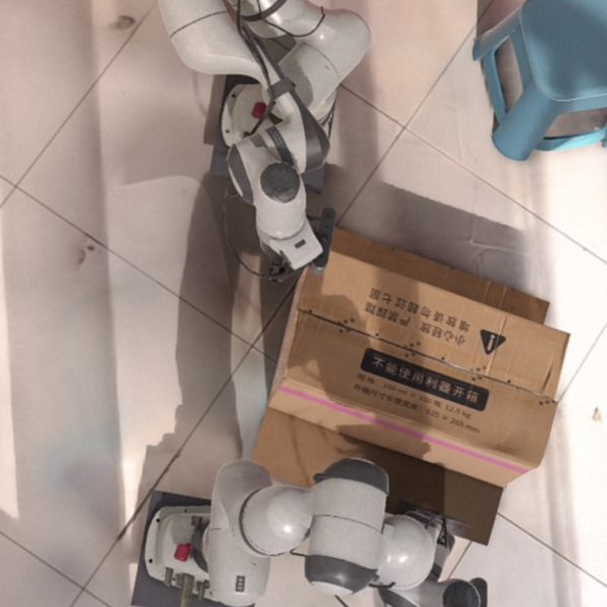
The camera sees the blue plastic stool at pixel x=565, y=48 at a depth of 3.42 m.
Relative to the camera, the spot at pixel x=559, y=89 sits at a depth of 3.40 m.
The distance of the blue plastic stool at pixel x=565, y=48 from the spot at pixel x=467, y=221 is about 0.43 m.
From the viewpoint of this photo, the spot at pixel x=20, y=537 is 3.29 m away.
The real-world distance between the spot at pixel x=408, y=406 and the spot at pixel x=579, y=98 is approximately 0.76 m.
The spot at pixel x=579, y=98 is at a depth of 3.41 m.
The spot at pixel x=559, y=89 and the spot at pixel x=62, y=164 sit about 1.05 m from each other.
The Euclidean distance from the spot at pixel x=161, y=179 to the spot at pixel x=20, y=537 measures 0.81 m.
